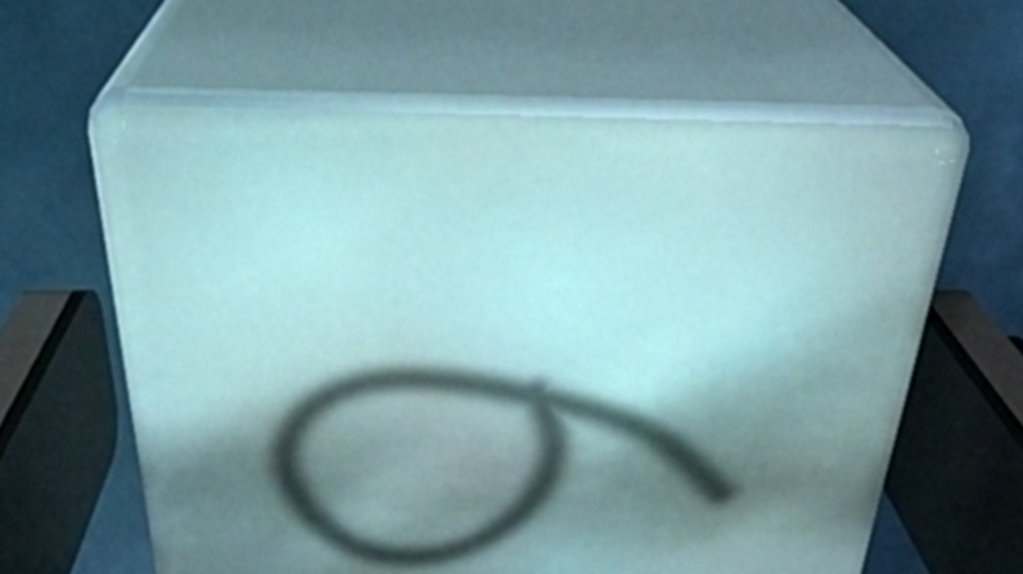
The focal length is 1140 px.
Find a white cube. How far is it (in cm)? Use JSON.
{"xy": [612, 260], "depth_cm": 9.3}
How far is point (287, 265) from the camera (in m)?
0.09
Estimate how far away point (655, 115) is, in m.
0.09
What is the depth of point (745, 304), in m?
0.10
